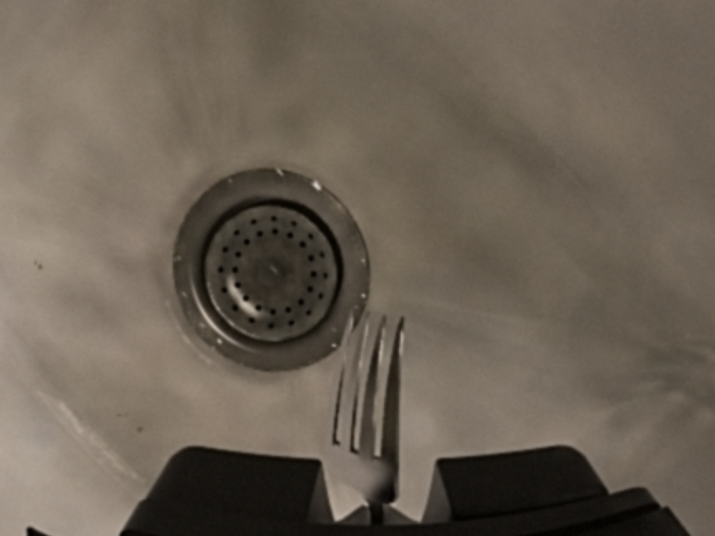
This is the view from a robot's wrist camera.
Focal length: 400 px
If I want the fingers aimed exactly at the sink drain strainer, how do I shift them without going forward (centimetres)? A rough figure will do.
left 5cm / up 6cm
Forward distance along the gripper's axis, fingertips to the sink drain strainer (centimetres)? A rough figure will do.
about 13cm
